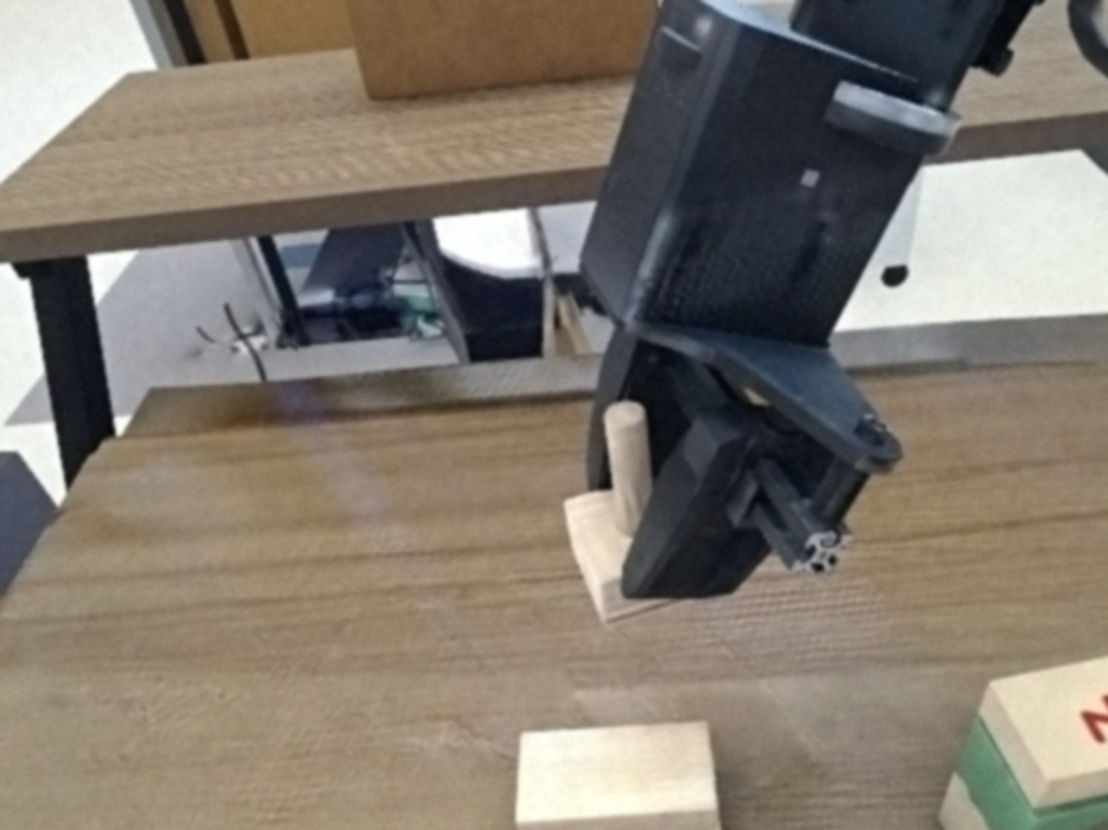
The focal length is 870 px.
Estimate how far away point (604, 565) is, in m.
0.200
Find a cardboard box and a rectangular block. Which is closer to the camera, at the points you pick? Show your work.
Cardboard box: at (585, 7), depth ≈ 40.7 cm
Rectangular block: at (559, 786), depth ≈ 26.6 cm
Compare the depths: 26.6 < 40.7
Closer: rectangular block
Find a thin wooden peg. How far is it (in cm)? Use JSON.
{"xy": [625, 465], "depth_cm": 19.1}
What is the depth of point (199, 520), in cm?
41.7
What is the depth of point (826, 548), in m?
0.154
